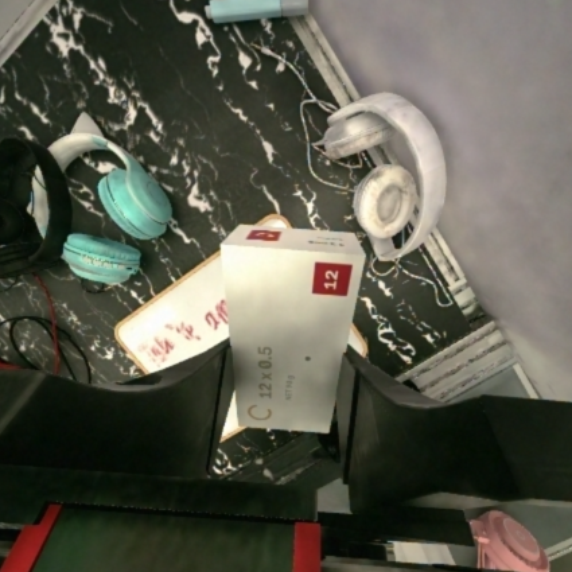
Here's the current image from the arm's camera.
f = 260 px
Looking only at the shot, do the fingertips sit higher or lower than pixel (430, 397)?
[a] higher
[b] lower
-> [a]
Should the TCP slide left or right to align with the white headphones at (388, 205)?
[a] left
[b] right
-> [b]
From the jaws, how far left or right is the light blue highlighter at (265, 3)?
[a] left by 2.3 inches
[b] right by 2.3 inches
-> [a]
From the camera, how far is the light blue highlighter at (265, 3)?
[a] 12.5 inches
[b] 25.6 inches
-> [a]
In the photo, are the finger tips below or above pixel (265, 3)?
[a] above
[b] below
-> [b]
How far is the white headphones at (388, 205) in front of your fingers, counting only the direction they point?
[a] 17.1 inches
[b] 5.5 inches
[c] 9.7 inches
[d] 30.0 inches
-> [c]
